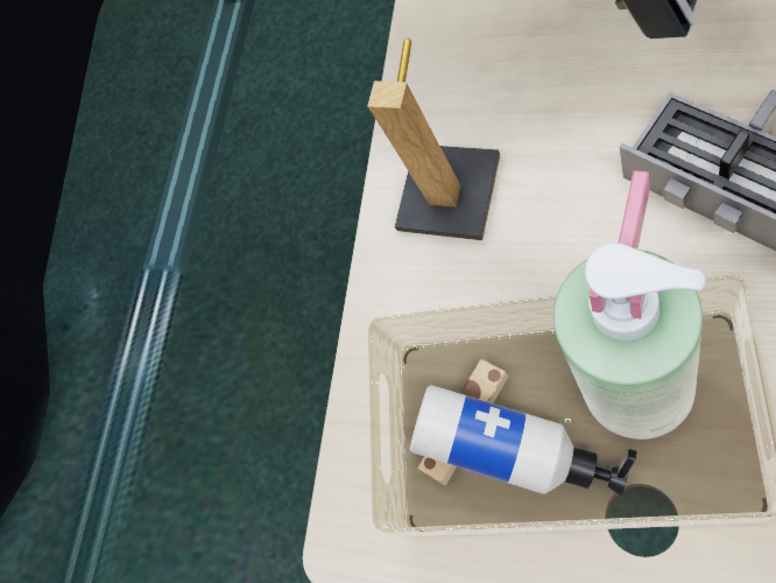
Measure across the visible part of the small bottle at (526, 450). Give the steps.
True size ≈ 14.9 cm
Opposite edges: (418, 416), (626, 482)
Size in the image = sqrt((626 - 418)^2 + (482 - 416)^2) = 218 px
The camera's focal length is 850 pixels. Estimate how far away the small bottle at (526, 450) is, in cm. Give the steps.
Distance = focal length * true size / size in the image = 850 * 14.9 / 218 = 58.1 cm
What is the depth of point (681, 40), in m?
0.715
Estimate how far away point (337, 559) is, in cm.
65.5
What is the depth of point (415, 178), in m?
0.681
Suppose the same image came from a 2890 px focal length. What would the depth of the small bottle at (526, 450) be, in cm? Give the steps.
Distance = focal length * true size / size in the image = 2890 * 14.9 / 218 = 197.5 cm
